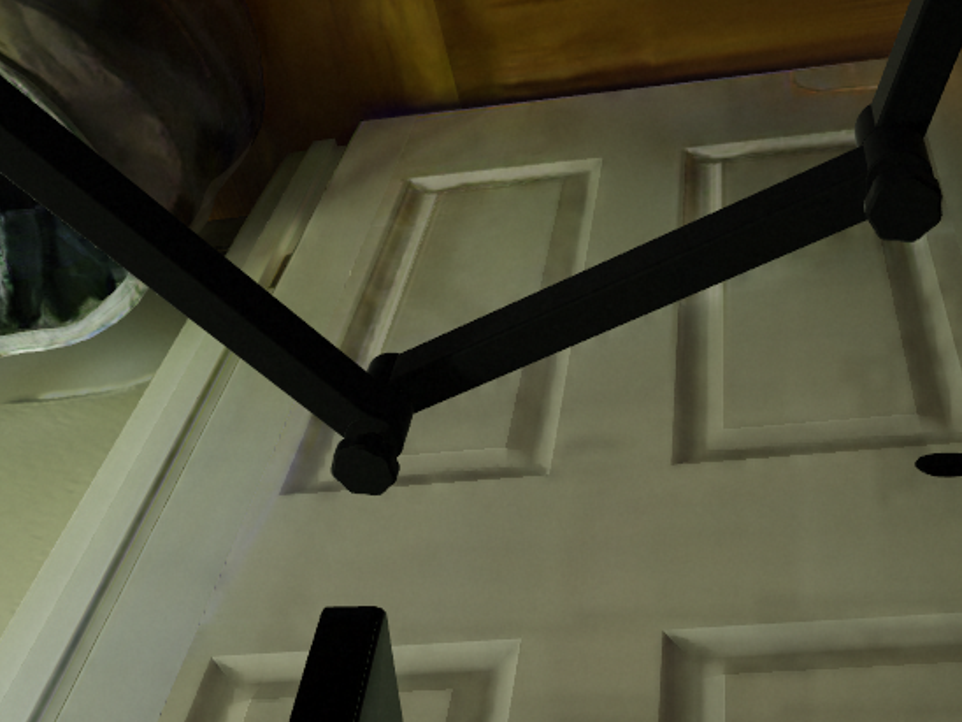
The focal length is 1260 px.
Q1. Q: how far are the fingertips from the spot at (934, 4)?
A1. 365 mm, roughly.

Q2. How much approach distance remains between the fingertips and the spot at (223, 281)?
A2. Estimated 338 mm.

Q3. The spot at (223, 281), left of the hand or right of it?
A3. Left for the spot at (223, 281).

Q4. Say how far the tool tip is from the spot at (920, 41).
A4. About 366 mm from the spot at (920, 41).

